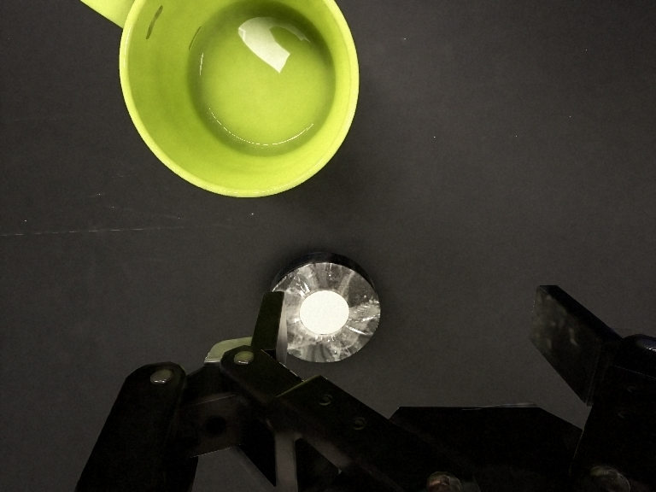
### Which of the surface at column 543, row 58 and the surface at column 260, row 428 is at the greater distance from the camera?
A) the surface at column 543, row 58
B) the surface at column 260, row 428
A) the surface at column 543, row 58

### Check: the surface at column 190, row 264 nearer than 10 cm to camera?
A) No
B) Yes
A) No

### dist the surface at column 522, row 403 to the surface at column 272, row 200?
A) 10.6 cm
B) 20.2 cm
B) 20.2 cm

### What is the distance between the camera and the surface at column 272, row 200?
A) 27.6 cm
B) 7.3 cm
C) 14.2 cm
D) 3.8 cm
A) 27.6 cm

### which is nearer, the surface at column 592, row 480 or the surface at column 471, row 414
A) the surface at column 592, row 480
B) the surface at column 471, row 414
A) the surface at column 592, row 480

